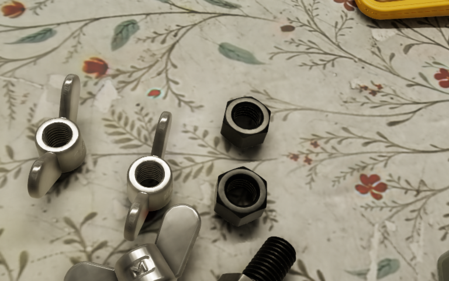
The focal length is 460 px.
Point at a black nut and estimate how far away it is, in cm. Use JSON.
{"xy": [243, 216], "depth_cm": 18.6}
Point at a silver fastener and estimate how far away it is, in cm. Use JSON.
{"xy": [48, 154], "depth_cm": 18.1}
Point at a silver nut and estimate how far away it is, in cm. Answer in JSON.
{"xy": [149, 201], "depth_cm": 18.5}
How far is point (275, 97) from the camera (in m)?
0.235
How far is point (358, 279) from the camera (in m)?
0.192
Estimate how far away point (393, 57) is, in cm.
26.0
